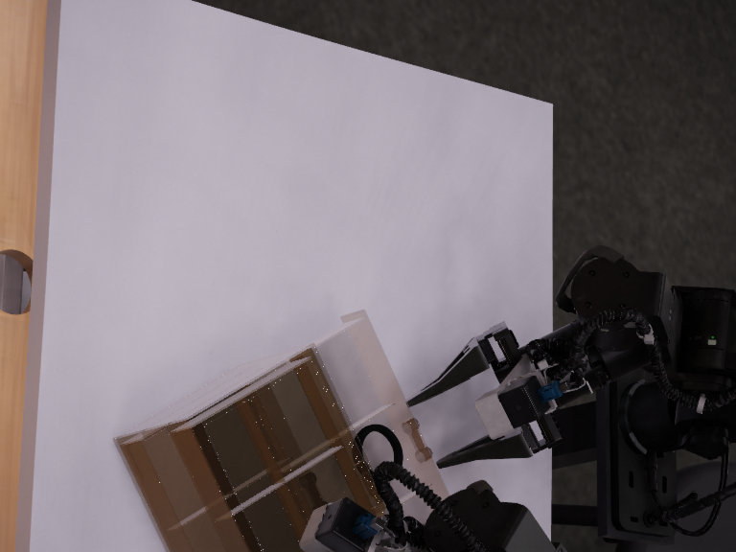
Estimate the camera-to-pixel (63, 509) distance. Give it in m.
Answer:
1.80 m.
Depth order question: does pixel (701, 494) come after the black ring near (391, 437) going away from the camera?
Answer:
Yes.
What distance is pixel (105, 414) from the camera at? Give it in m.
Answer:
1.84 m.
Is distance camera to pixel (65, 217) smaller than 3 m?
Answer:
Yes.
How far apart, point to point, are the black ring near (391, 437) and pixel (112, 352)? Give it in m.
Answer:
0.24 m.
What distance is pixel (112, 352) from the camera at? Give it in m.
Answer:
1.85 m.
